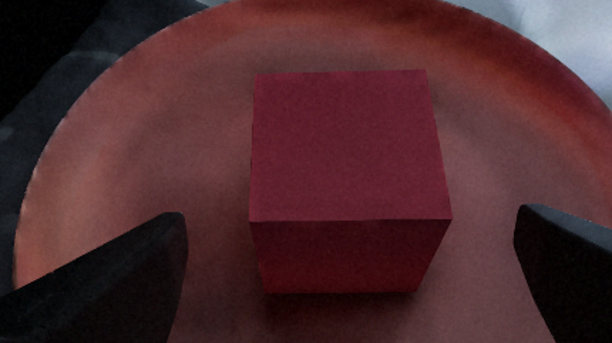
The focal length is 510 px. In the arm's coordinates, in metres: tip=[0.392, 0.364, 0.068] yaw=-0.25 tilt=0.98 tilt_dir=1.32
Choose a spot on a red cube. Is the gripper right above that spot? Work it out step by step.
Red cube: at (326, 201)
Spot straight below the gripper: (338, 313)
Gap right in the picture ≈ -0.004 m
Gap up in the picture ≈ 0.013 m
Picture right, in the arm's axes = (cos(yaw), sin(yaw)) = (cos(-0.25), sin(-0.25)) = (0.969, -0.247)
Picture up, in the arm's axes = (-sin(yaw), cos(yaw)) = (0.247, 0.969)
Move = gap right · picture right + gap up · picture up = -0.004 · (0.969, -0.247) + 0.013 · (0.247, 0.969) = (-0.001, 0.014) m
Goal = tip + move = (0.392, 0.364) + (-0.001, 0.014) = (0.391, 0.378) m
Length of the move = √((-0.001)² + 0.014²) = 0.014 m
Lined up (within 0.02 m)? 0.014 < 0.02, so yes
